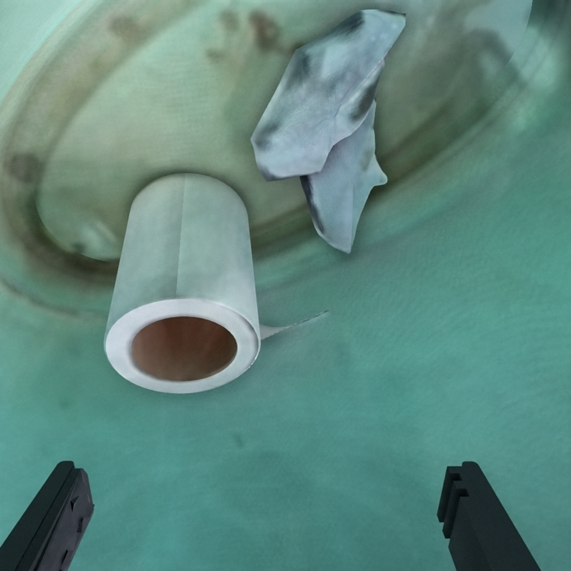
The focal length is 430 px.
> What's the depth of the crumpled white paper at (x=323, y=77) in this frame?
7.3 inches
> Figure out whether the point at (x=394, y=84) or the point at (x=110, y=242) is nearer the camera.
the point at (x=394, y=84)
> What's the range from the camera to the white paper roll at (x=206, y=293)?
7.0 inches
> What's the range from the camera to the point at (x=337, y=402)?
9.0 inches
> Please tell me the depth of the point at (x=477, y=13) as seen from the camera.
8.2 inches
> Give me the range from the camera to the point at (x=315, y=3).
7.7 inches
> How far off is the crumpled white paper at (x=323, y=77) from the white paper roll at (x=206, y=293)?
4.1 inches
